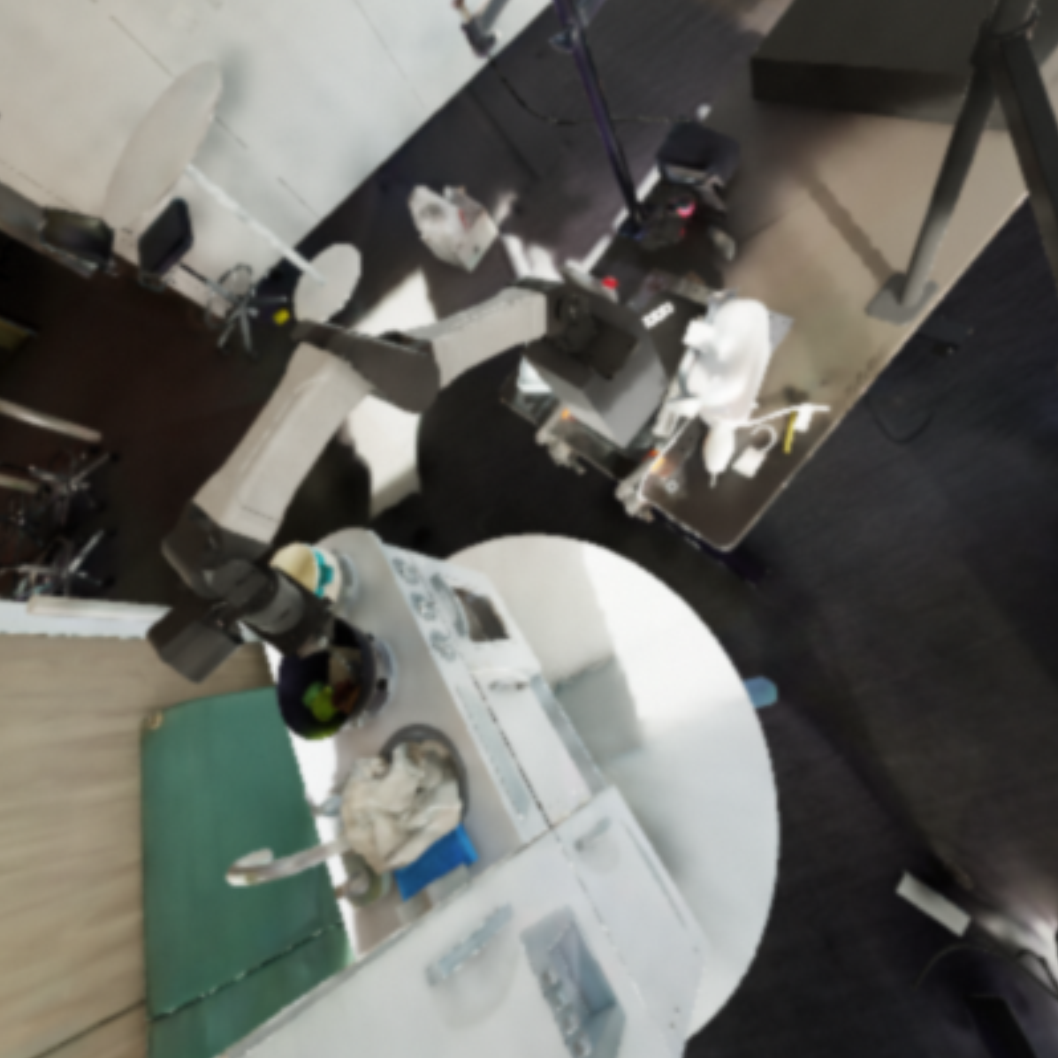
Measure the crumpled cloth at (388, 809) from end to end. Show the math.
True size ≈ 15.8 cm
Edges: (344, 827), (458, 783)
Size in the image = √((458 - 344)² + (827 - 783)²) = 122 px
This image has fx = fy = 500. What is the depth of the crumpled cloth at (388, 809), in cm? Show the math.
Depth = focal length · true size / size in the image = 500 · 15.8 / 122 = 64.8 cm
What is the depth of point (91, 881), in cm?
134.5
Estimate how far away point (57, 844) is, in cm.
132.7
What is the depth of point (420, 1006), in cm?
38.1
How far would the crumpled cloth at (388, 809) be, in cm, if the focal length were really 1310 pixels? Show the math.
Depth = focal length · true size / size in the image = 1310 · 15.8 / 122 = 169.7 cm
